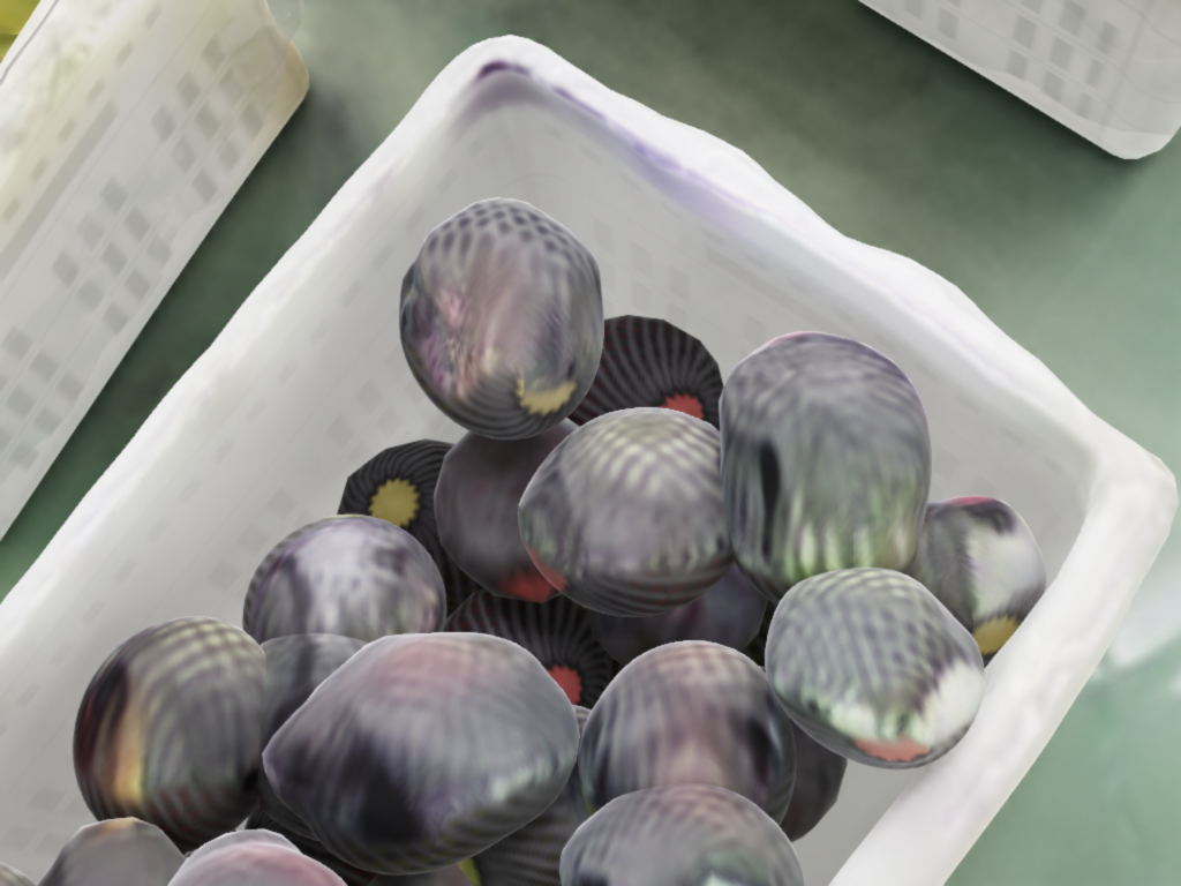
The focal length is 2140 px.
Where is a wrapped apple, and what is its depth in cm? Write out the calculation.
Pixel: (835, 399)
Opposite edges: (805, 331), (843, 568)
Size in the image = sqrt((843 - 805)**2 + (568 - 331)**2) = 240 px
Real size ~ 10.1 cm
Depth = focal length * real size / size in the image = 2140 * 10.1 / 240 = 90.1 cm
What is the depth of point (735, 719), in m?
0.830
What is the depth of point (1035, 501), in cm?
93.4
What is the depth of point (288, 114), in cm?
118.6
